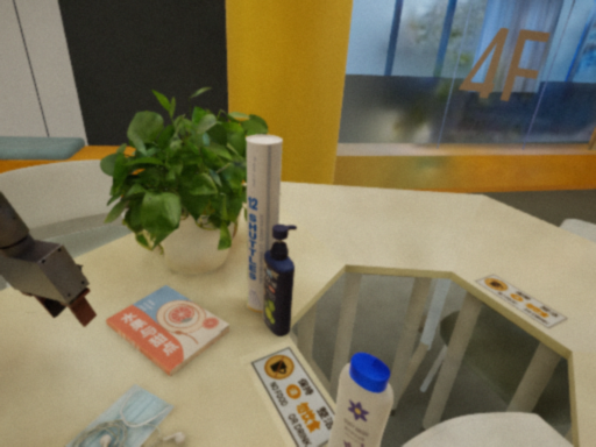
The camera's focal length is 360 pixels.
The camera is separated from the dark blue pump bottle near (277,279) by 69.9 cm.
Looking through the camera, the blue face mask near (140,405) is about 60.5 cm away.
From the look of it, the surface at (125,243) is 105.2 cm from the camera.
Behind the white bottle near (354,416), at a greater camera distance, sits the flat rectangular sign near (274,370), by 21.5 cm.
The photo places the surface at (502,446) at a depth of 56.3 cm.
